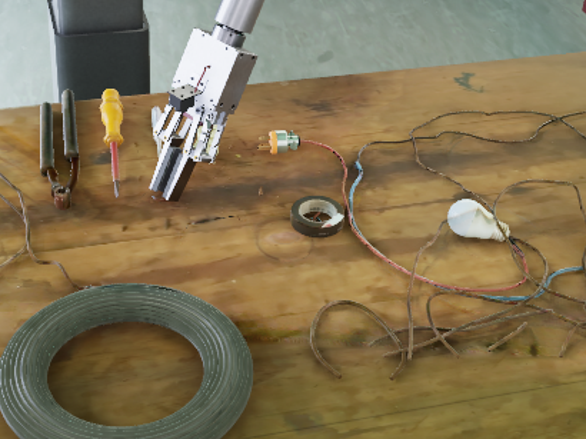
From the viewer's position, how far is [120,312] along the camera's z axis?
4.193ft

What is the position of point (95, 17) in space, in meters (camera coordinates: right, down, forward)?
(-0.330, -0.335, 1.898)

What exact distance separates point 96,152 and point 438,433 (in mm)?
636

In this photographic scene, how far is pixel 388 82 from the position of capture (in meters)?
1.757

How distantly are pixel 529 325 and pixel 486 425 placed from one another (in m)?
0.171

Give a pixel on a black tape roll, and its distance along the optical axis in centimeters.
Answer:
(298, 208), 146.0 centimeters

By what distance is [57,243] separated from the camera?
4.608ft

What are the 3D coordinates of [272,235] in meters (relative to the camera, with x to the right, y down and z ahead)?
(-0.026, 0.019, 1.442)

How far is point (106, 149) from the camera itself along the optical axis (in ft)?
5.156

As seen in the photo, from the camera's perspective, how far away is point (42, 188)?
149.3cm

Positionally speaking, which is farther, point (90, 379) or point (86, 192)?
point (86, 192)

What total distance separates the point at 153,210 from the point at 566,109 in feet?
2.156

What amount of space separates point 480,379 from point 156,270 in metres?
0.398

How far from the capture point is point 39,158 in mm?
1547

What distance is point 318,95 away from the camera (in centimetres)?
171.6

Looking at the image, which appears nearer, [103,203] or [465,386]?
[465,386]

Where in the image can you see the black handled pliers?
[67, 110]

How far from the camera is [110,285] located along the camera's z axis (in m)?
1.302

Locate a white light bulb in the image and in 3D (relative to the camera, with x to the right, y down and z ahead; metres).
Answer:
(465, 215), at (0.213, -0.006, 1.431)

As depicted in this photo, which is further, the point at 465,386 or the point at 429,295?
the point at 429,295
